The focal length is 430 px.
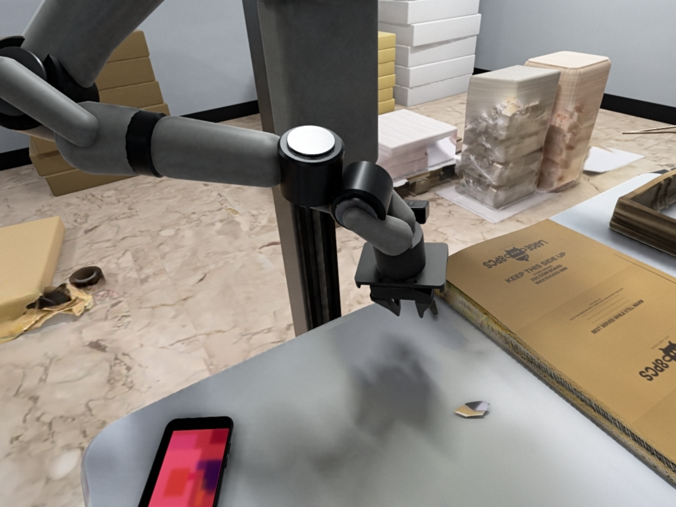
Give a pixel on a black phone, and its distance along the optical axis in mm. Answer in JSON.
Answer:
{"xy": [190, 484], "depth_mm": 449}

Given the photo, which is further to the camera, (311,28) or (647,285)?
(647,285)

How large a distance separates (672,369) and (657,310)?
10.6 centimetres

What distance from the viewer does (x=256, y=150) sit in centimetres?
39.8

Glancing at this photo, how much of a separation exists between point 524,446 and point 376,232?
11.66 inches

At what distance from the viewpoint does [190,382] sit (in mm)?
1511

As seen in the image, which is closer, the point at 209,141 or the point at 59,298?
the point at 209,141

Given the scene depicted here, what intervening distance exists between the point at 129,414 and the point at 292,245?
49.1 centimetres

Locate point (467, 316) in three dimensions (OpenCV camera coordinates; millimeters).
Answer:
(195, 95, 641)

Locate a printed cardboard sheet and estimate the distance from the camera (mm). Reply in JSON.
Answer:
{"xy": [606, 312], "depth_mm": 589}

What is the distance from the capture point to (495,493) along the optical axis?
435 mm

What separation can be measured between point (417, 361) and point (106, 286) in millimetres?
1853

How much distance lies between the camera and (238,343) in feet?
5.43

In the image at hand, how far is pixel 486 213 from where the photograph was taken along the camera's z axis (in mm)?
2350

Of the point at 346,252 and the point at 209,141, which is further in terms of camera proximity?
the point at 346,252

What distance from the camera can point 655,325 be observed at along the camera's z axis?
0.57 m

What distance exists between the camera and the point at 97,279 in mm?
1969

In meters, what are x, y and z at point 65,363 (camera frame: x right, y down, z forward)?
(-1.035, 0.417, 1.617)

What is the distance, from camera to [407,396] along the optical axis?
53.6cm
